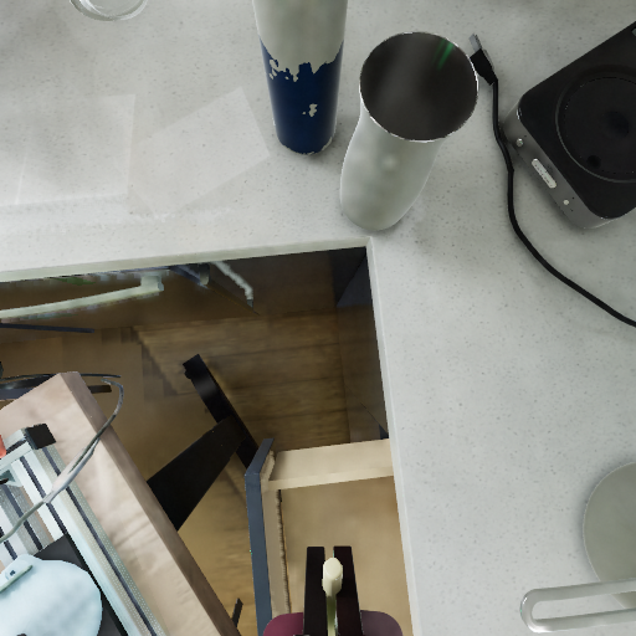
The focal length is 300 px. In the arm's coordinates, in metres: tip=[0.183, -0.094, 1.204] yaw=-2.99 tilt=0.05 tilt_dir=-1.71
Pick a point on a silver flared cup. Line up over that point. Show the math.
Silver flared cup: pixel (395, 80)
Spot straight below the gripper: (315, 367)
Error right in the image ≈ 0.058 m
Error up in the image ≈ 0.298 m
Image right, in the arm's axes = (cos(yaw), sin(yaw)) = (cos(-2.99), sin(-2.99)) = (-0.989, -0.151)
Image up, in the arm's axes = (-sin(yaw), cos(yaw)) = (0.151, -0.989)
Move = error right × image right + error up × image up = 0.058 × (-0.989, -0.151) + 0.298 × (0.151, -0.989) = (-0.012, -0.303) m
Target = tip + move = (0.183, -0.094) + (-0.012, -0.303) = (0.171, -0.397) m
Distance to move = √((-0.012)² + (-0.303)²) = 0.303 m
Lined up already (within 0.02 m)? 0.303 ≥ 0.02, so no
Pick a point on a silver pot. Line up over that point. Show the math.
Silver pot: pixel (608, 537)
Spot straight below the gripper: (315, 367)
Error right in the image ≈ 0.279 m
Error up in the image ≈ -0.094 m
Image right, in the arm's axes = (cos(yaw), sin(yaw)) = (cos(-2.99), sin(-2.99)) = (-0.989, -0.151)
Image up, in the arm's axes = (-sin(yaw), cos(yaw)) = (0.151, -0.989)
Move = error right × image right + error up × image up = 0.279 × (-0.989, -0.151) + (-0.094) × (0.151, -0.989) = (-0.290, 0.051) m
Target = tip + move = (0.183, -0.094) + (-0.290, 0.051) = (-0.107, -0.043) m
Distance to move = √((-0.290)² + 0.051²) = 0.294 m
Lined up already (within 0.02 m)? 0.294 ≥ 0.02, so no
